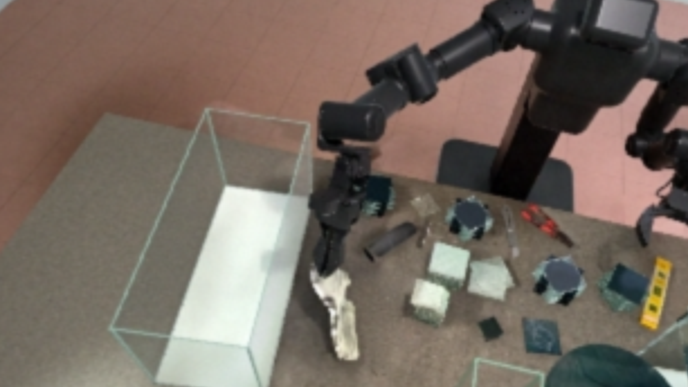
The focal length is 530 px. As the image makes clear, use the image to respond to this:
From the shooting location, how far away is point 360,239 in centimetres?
144.6

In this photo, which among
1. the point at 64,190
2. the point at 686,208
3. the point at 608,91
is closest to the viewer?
the point at 686,208

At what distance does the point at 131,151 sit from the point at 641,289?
147.0 cm

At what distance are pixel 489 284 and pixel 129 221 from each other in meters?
0.971

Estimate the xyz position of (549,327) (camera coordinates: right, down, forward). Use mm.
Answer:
(525, 340, 1290)

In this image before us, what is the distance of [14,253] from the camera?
54.95 inches

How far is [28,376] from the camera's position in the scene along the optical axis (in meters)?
1.204

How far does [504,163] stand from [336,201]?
108.7cm

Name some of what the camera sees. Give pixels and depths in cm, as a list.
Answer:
- glass tank [216, 248]: 141.0 cm
- crumpled beige-grey cloth [340, 322]: 121.7 cm

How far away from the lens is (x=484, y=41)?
4.231 feet

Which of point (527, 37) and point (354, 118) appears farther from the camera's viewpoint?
point (527, 37)

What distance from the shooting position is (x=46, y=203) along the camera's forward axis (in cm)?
149.2

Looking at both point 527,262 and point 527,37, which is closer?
point 527,37

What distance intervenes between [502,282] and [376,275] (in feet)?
1.088

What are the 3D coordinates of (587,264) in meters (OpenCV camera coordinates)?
(0.681, 0.197, 1.414)

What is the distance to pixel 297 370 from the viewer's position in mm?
1220

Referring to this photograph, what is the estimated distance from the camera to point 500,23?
4.128ft

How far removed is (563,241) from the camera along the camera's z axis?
144.3 cm
